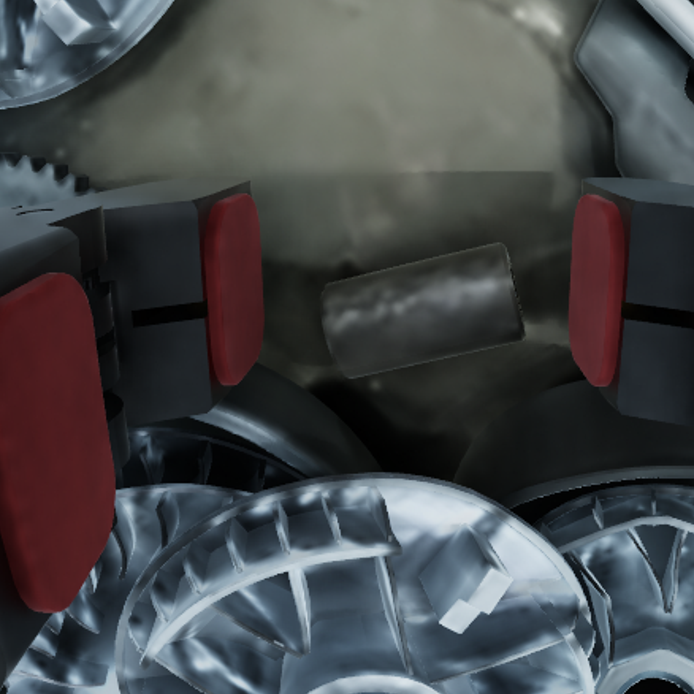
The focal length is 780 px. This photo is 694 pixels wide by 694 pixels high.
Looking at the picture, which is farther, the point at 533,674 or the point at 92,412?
the point at 533,674

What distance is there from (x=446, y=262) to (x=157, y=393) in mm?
76

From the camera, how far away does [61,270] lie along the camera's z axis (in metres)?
0.087

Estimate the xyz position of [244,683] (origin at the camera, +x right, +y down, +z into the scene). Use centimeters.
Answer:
(-2.2, 7.0, 15.3)

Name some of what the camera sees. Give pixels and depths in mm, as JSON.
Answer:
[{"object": "metal bushing", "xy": [409, 309], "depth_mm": 176}]

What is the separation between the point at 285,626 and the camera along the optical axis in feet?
0.483

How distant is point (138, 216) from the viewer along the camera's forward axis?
12.5 cm

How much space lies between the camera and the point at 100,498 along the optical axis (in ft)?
0.299

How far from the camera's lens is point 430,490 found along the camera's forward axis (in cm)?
14.9

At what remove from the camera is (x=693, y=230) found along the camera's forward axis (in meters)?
0.117

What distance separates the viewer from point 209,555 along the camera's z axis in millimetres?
153

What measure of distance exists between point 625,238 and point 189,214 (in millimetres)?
73

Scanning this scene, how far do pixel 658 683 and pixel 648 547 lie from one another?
7.5 cm

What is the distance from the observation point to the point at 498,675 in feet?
0.528

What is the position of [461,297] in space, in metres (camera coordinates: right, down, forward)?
(0.025, -0.011, 0.172)

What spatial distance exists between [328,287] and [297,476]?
1.80 inches
